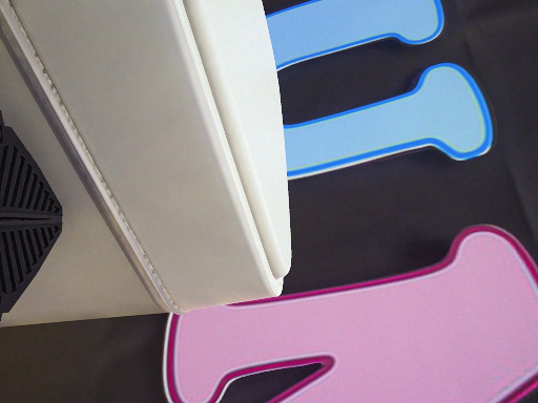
**Question:** Aligning with the spot at (127, 272). Lateral correction? Vertical correction?
A) 29 millimetres left, 20 millimetres up B) 29 millimetres left, 20 millimetres down C) 29 millimetres right, 20 millimetres down D) 29 millimetres right, 20 millimetres up
**Answer:** C)

**Question:** how far up or down should you move the gripper, in its own frame, to line up on the spot at (271, 210)?
**Answer:** 4 millimetres up

**Question:** For alignment with the spot at (271, 210), would you move the gripper left or right?
A) right B) left
**Answer:** A)

**Question:** What vertical jog, in the gripper's frame, puts the fingertips in line with the spot at (59, 314)?
A) 40 millimetres down B) 40 millimetres up
**Answer:** A)

